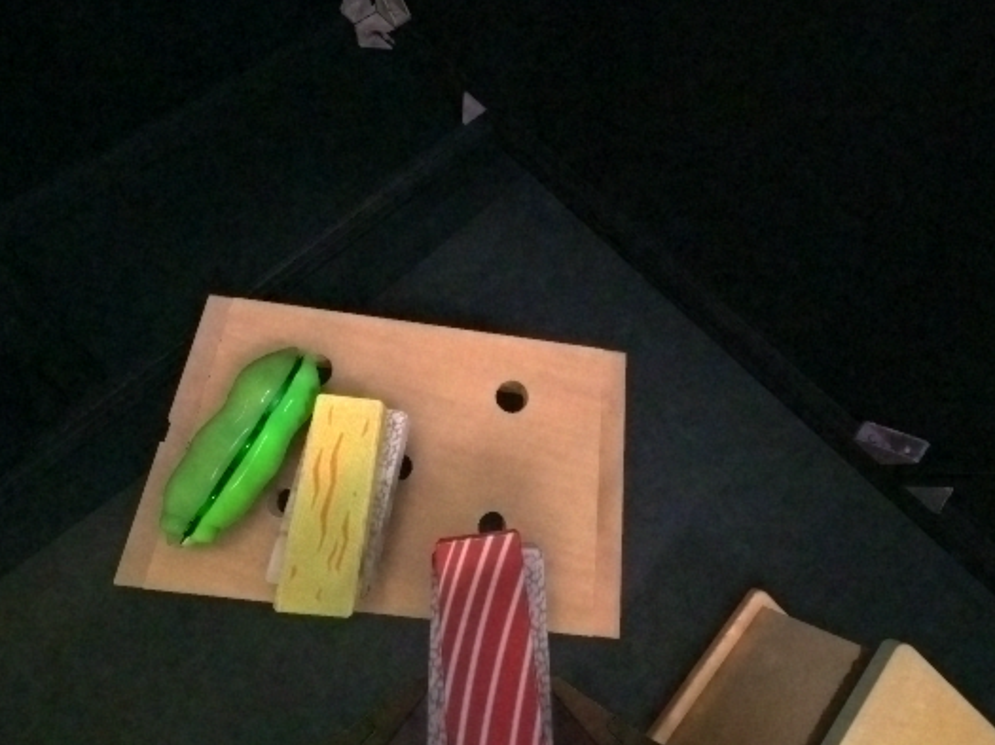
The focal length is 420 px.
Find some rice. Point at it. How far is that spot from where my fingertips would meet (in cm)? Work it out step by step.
Where the fingertips would meet: at (494, 687), depth ≈ 13.7 cm
Rice: at (393, 436), depth ≈ 17.3 cm
Ahead = object depth − fingertip depth = 17.3 − 13.7 = 3.6 cm
Right of the fingertips ≈ -4.1 cm
Down from the fingertips ≈ -7.4 cm
Distance = √(ahead² + right² + down²) = √(3.6² + (-4.1)² + (-7.4)²) = 9.2 cm
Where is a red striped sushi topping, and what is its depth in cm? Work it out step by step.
Location: (476, 689)
Edges: (445, 707), (538, 696)
Size in pixels = √((538 − 445)² + (707 − 696)²) = 94 px
Real size ≈ 2.5 cm
Depth = focal length × real size / size in pixels = 420 × 2.5 / 94 = 11.2 cm
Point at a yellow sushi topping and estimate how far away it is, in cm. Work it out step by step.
Location: (347, 505)
Edges: (295, 501), (371, 512)
Size in pixels = √((371 − 295)² + (512 − 501)²) = 77 px
Real size ≈ 2.7 cm
Depth = focal length × real size / size in pixels = 420 × 2.7 / 77 = 14.7 cm
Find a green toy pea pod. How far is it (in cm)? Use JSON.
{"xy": [296, 385], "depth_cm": 17.4}
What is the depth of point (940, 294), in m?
0.236
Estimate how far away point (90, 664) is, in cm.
26.3
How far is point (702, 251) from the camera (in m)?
0.338
